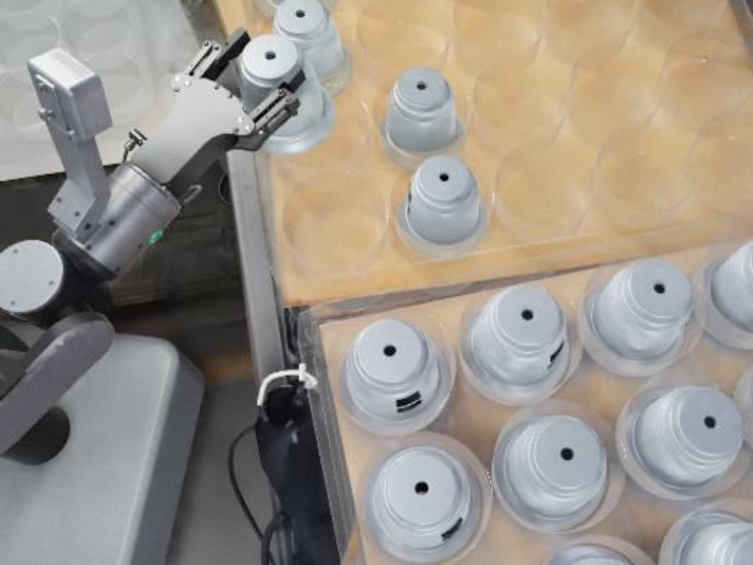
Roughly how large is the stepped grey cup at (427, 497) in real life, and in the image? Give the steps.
Physical size ≈ 9.0 cm
Opposite edges: (380, 544), (464, 461)
Size in pixels = √((464 − 380)² + (544 − 461)²) = 118 px
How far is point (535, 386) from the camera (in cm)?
58.6
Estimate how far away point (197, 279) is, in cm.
166.1
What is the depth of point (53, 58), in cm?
46.2
